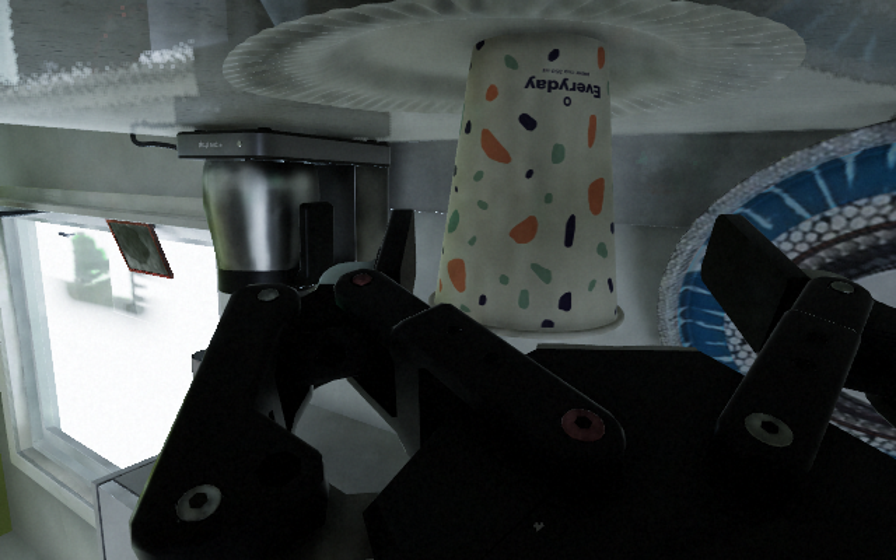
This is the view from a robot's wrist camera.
Of the spot at pixel (174,88) and the patterned paper cup, which do my fingertips lie closer to?
a) the spot at pixel (174,88) b) the patterned paper cup
Answer: b) the patterned paper cup
does the gripper need to shift right to line up with the spot at pixel (786,81)
a) Yes b) No
Answer: a) Yes
Left or right of the gripper: the spot at pixel (296,58)?
a) left b) right
Answer: a) left
Question for the scene: gripper goes 25 centimetres ahead in its facing direction — is the spot at pixel (786,81) still beyond it?
a) Yes b) No
Answer: b) No
Tell me whether the jaws would still fall short of the spot at pixel (296,58) once pushed 10 centimetres along their axis.
a) Yes b) No
Answer: b) No
